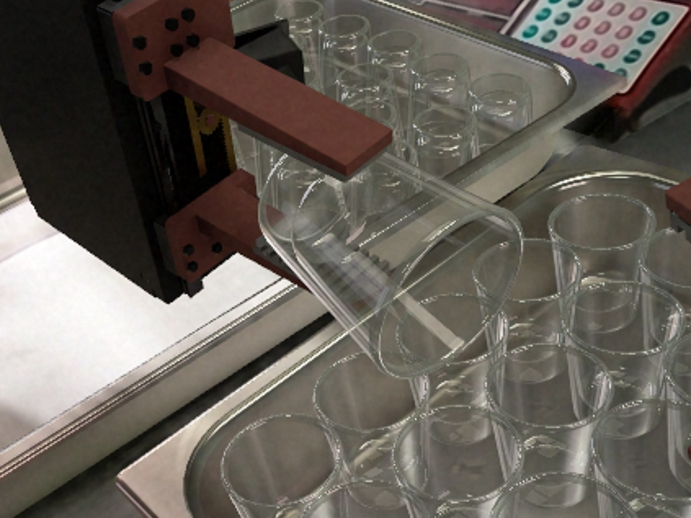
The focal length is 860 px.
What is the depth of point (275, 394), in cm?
38.8
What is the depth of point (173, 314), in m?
0.539
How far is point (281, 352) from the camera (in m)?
0.505
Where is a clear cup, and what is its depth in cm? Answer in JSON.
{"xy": [391, 226], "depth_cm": 20.7}
